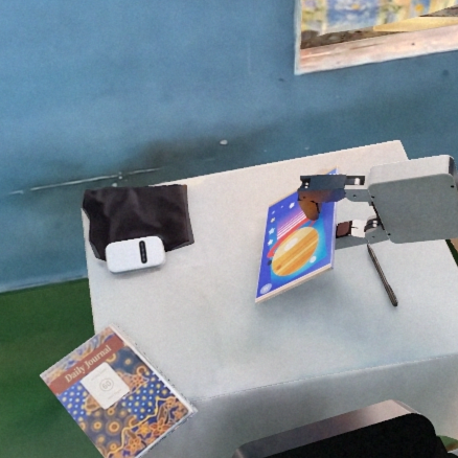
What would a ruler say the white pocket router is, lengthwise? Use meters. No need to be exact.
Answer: 0.1 m
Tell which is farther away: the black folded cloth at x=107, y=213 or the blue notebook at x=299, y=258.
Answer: the black folded cloth
